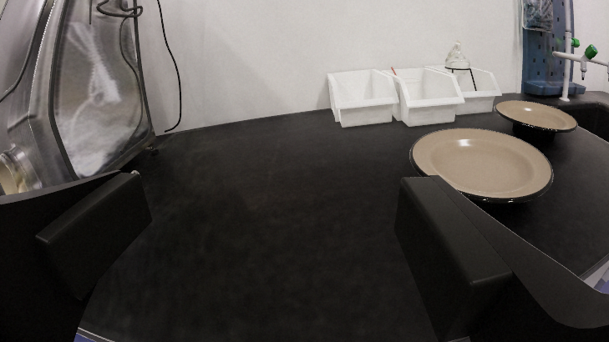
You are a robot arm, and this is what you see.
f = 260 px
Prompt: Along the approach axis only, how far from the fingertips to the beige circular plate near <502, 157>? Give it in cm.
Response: 26.9 cm

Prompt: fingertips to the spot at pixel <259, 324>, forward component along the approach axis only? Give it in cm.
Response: 7.3 cm

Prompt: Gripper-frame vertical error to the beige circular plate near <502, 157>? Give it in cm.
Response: down: 8.0 cm

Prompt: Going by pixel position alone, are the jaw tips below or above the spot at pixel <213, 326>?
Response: above

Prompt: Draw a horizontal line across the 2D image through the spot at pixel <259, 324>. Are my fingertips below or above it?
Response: above

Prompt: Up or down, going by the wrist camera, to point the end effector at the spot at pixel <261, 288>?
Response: down

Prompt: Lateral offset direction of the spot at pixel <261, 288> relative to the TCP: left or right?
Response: left

